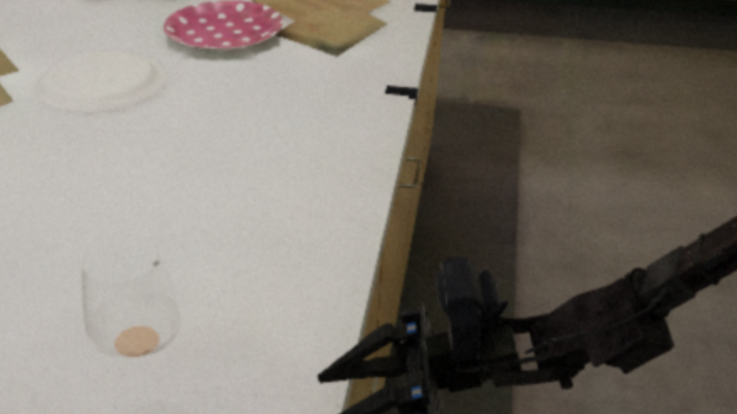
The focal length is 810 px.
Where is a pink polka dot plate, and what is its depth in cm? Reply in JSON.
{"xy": [196, 25], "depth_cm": 158.8}
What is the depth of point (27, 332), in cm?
93.5
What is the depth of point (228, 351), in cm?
90.9
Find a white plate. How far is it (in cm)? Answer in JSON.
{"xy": [126, 76], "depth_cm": 139.0}
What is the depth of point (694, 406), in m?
2.034
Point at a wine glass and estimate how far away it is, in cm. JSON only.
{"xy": [131, 307], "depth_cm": 66.7}
